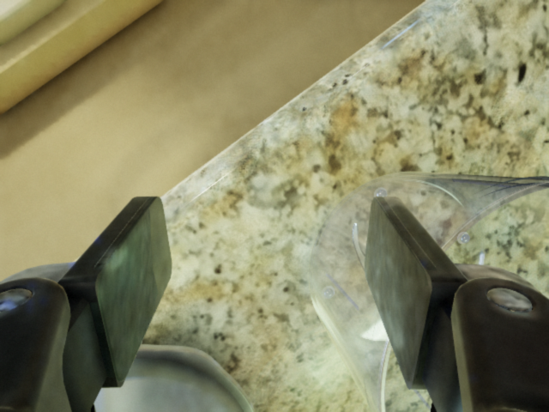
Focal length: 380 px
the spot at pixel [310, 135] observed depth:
212 mm.
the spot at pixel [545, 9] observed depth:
230 mm.
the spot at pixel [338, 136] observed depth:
216 mm.
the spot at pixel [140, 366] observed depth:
181 mm.
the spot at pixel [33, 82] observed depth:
281 mm.
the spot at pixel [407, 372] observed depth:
65 mm.
